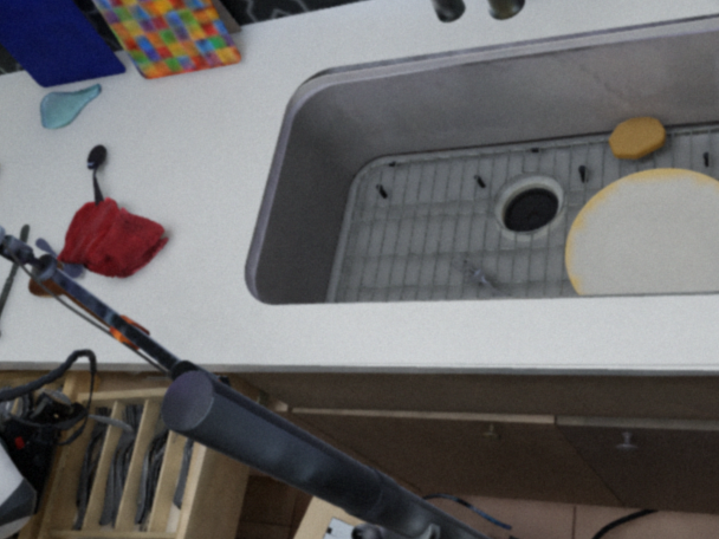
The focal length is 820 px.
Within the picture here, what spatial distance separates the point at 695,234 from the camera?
1.165 metres

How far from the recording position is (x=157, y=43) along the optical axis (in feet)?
4.865

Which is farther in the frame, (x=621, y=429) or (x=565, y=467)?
(x=565, y=467)

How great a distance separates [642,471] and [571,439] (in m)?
0.204

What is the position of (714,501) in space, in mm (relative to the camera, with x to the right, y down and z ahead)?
(656, 429, 1481)

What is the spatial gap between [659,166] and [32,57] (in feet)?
3.943

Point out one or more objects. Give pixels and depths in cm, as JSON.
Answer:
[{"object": "sink rack", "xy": [583, 176], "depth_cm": 131.5}, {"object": "blue cutting board", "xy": [46, 41], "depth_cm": 158.8}, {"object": "cabinet door", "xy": [504, 456], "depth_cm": 143.0}, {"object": "red towel", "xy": [122, 248], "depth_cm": 129.9}]

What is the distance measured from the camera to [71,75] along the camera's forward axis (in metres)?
1.648

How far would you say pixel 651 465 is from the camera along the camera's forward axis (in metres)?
1.309

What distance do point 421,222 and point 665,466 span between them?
573 mm

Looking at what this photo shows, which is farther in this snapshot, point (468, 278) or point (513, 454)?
point (513, 454)

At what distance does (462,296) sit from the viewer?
1.335m

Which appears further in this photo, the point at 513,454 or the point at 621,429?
the point at 513,454

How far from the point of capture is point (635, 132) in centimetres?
127.1

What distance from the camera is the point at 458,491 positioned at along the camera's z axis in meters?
1.804

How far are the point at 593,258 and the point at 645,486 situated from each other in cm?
50.3

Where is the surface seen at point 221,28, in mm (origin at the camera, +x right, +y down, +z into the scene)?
(-236, -414, 1415)

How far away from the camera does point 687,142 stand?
1.276m
